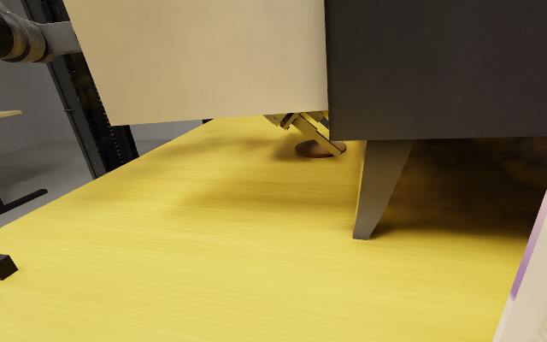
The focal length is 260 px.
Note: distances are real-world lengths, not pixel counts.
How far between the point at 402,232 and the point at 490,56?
0.163 meters

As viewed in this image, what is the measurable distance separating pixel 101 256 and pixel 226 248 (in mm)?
129

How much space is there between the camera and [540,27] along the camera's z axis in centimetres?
14.2

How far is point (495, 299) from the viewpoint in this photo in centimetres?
18.1

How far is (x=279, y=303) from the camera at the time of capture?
19.5cm

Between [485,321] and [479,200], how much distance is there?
169mm

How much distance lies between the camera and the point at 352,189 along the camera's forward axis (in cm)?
34.3

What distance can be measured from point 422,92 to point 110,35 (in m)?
0.261

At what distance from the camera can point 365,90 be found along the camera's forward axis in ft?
0.590

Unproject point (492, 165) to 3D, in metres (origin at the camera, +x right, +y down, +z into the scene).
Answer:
(0.308, -0.008, 0.367)

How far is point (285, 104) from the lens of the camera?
0.222 m

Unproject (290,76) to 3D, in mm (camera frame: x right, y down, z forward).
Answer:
(13, -76, 211)

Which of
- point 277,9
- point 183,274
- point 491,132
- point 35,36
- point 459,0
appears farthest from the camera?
point 35,36

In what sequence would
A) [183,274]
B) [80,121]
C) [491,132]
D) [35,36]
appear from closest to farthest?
[491,132], [183,274], [35,36], [80,121]

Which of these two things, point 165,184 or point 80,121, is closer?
point 165,184

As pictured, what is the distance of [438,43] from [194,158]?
1.467 feet

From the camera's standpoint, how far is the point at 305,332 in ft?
0.567

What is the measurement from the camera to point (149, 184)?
0.424 m

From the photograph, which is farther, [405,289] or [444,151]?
[444,151]

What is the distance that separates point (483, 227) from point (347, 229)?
0.415 ft

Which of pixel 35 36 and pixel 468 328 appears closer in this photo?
pixel 468 328

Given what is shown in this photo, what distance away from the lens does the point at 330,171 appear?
40.1 centimetres

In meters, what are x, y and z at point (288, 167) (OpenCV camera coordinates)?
(0.025, -0.006, 0.433)
